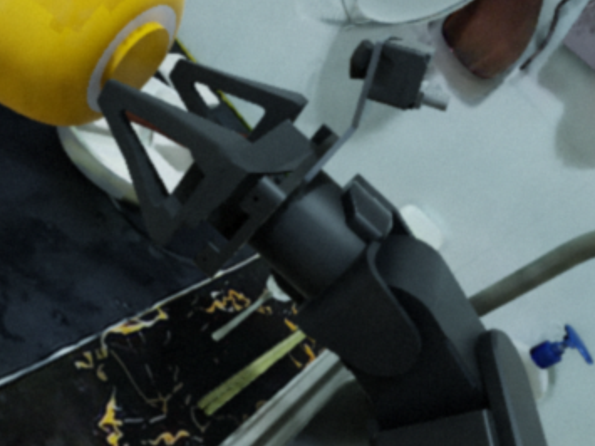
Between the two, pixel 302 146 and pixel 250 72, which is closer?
pixel 302 146

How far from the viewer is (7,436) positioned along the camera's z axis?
0.33 m

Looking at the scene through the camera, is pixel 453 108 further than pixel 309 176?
Yes

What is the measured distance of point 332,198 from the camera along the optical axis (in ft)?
0.90

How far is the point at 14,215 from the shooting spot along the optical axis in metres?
0.44

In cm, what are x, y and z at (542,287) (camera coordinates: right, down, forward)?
(28.3, 7.6, 65.9)

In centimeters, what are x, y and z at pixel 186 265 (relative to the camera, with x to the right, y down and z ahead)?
(-11.2, 4.3, 53.8)

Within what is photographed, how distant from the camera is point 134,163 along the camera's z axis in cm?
26.1

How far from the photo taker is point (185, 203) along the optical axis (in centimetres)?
24.6

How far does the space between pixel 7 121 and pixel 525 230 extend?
1.865 ft

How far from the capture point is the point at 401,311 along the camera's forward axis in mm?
257

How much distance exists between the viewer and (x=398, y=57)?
9.29 inches

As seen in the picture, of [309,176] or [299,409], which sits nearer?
[309,176]

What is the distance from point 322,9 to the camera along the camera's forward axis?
0.71 m

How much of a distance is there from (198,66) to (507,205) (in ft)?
1.51

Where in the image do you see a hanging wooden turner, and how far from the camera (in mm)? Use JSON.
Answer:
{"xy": [498, 25], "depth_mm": 605}

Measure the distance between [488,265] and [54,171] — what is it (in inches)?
19.89

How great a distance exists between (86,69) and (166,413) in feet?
0.91
